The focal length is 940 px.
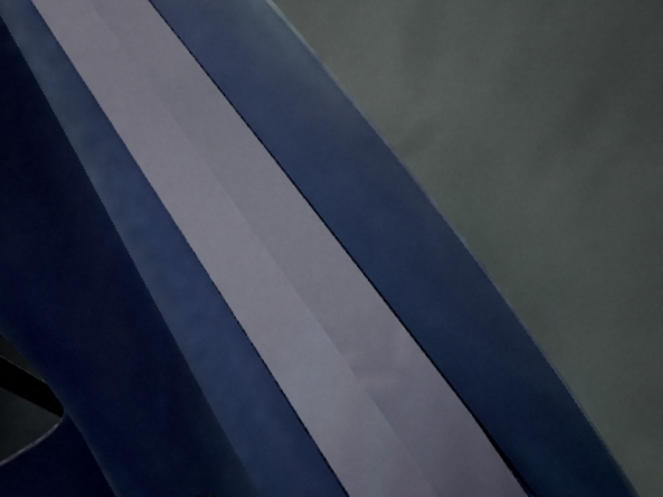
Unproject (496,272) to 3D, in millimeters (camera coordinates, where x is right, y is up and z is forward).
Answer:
(166, -24, 948)

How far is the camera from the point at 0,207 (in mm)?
241

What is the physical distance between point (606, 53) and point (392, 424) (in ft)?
3.51

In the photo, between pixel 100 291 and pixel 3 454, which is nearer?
pixel 100 291

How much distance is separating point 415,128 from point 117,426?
88.2 cm

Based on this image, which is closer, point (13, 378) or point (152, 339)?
point (152, 339)

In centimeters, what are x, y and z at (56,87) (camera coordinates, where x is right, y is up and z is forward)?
(-1.8, 1.1, 6.3)

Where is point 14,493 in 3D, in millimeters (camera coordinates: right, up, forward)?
(-161, -125, 483)

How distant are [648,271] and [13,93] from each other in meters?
0.79

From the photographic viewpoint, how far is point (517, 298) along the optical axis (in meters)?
0.93

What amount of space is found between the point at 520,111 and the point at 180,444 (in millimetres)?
910

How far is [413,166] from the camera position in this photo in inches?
41.11

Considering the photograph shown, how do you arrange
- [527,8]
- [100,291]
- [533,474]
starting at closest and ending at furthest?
[533,474], [100,291], [527,8]

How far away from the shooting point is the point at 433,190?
3.348ft

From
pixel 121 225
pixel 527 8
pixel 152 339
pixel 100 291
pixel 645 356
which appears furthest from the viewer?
pixel 527 8

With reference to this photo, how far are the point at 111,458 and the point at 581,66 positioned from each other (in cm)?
90.8

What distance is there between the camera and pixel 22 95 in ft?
0.65

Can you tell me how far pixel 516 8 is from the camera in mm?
1109

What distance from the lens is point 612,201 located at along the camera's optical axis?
37.23 inches

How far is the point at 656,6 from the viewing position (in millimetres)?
1046

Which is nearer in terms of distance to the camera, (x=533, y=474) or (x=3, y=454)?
(x=533, y=474)

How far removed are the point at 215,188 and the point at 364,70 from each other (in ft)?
3.66

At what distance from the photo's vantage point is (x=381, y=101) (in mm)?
1105
